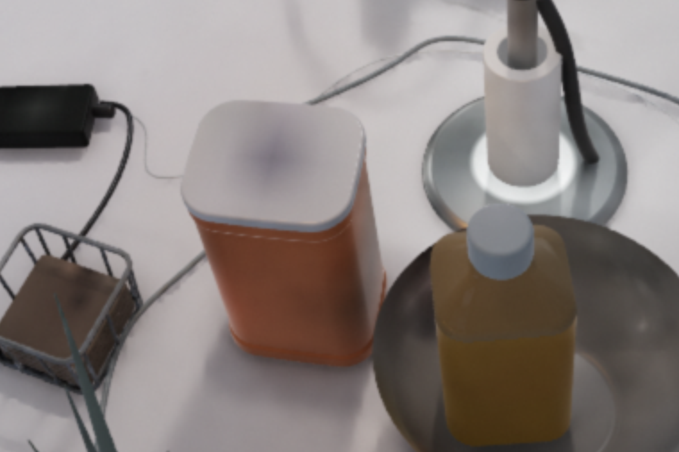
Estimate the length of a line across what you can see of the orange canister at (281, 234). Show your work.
Physical size ~ 14.4 cm
Opposite edges: (204, 246), (375, 220)
Size in pixels = sqrt((375 - 204)**2 + (246 - 220)**2) = 173 px
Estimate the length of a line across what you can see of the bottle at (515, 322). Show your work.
Physical size ~ 9.6 cm
Opposite edges: (436, 331), (576, 316)
Size in pixels = sqrt((576 - 436)**2 + (331 - 316)**2) = 141 px
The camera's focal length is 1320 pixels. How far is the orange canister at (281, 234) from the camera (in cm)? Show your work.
Distance = focal length * physical size / size in pixels = 1320 * 14.4 / 173 = 109.9 cm
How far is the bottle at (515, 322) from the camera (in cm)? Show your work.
Distance = focal length * physical size / size in pixels = 1320 * 9.6 / 141 = 89.9 cm
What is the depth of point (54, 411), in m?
1.143
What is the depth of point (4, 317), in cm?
116.9
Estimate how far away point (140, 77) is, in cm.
136.8
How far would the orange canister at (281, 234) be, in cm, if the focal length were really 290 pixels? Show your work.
Distance = focal length * physical size / size in pixels = 290 * 14.4 / 173 = 24.1 cm
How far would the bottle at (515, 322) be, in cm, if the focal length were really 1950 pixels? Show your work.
Distance = focal length * physical size / size in pixels = 1950 * 9.6 / 141 = 132.8 cm
